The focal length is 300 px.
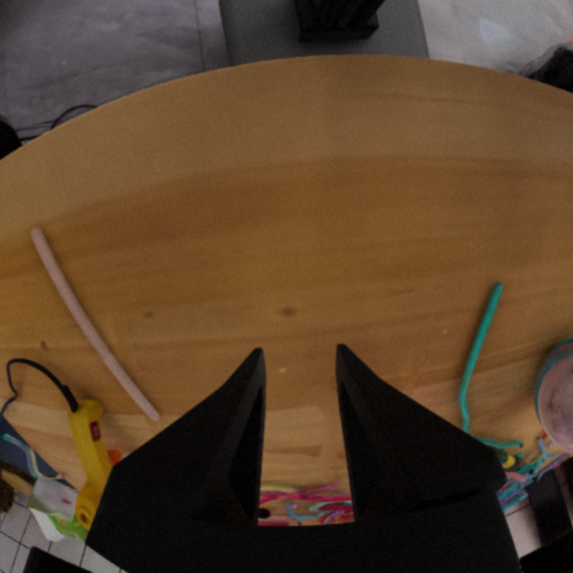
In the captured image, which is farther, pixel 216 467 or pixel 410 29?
pixel 410 29

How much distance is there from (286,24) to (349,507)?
839mm

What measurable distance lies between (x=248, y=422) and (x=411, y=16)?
0.81m

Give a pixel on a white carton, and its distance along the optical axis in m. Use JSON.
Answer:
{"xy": [62, 501], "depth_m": 0.306}

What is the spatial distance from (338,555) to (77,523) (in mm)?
628

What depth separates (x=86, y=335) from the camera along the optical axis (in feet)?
0.53

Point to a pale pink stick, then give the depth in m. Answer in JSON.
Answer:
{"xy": [57, 272], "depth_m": 0.141}

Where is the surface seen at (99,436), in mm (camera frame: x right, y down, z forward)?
(-151, 121, 188)

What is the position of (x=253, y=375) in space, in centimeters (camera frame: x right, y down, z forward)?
(-1.0, 2.7, 8.8)

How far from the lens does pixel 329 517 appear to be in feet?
0.96

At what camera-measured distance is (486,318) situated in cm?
16.0

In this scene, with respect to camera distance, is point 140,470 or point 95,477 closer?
point 140,470

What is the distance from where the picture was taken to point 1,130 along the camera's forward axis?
320 millimetres

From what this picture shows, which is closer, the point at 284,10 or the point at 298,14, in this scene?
the point at 298,14

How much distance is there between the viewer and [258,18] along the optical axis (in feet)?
1.52

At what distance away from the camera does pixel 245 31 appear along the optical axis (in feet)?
1.57

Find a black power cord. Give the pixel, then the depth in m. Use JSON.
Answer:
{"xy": [31, 363], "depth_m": 0.167}

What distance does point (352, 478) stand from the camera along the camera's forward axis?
0.272ft

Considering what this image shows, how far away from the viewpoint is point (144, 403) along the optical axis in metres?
0.19

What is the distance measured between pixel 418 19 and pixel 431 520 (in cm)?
82.5
